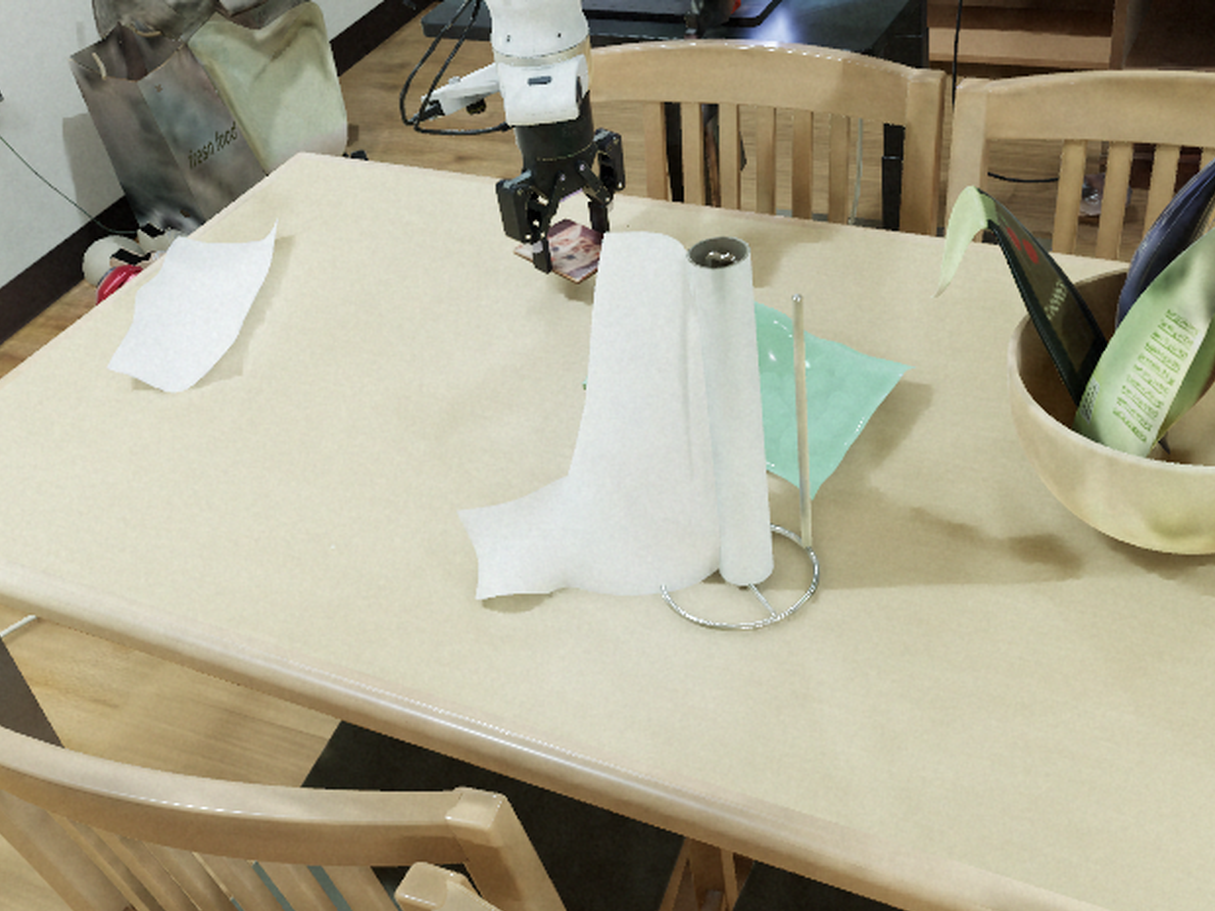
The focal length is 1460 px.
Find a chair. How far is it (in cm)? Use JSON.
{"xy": [824, 71], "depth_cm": 158.1}
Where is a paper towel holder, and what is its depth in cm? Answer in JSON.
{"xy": [804, 600], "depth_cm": 109.4}
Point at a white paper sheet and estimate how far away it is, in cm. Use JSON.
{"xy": [167, 335], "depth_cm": 150.3}
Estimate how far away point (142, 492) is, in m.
1.315
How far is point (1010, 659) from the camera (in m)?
1.031
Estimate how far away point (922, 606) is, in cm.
108.2
